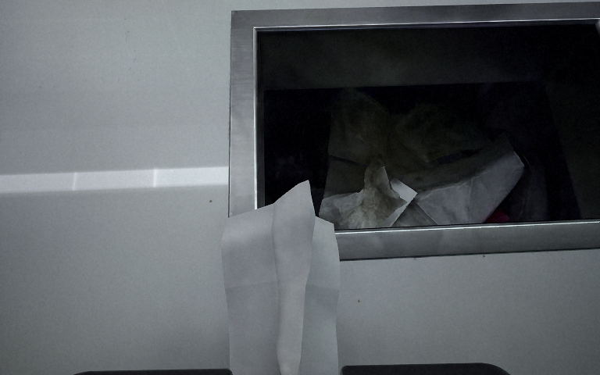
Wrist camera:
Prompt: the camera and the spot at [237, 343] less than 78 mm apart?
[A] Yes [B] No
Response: B

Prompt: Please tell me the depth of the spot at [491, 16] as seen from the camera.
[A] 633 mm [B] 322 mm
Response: B

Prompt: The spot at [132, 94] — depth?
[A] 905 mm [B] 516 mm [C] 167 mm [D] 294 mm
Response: D

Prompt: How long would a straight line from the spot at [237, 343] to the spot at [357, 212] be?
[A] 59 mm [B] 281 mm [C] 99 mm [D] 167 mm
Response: B

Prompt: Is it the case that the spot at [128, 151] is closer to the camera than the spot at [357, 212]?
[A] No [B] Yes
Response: B

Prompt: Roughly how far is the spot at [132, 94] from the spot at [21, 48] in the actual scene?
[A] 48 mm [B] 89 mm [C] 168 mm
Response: B

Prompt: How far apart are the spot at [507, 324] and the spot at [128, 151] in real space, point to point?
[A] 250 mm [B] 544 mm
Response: A

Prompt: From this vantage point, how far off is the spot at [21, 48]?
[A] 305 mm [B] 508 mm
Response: A

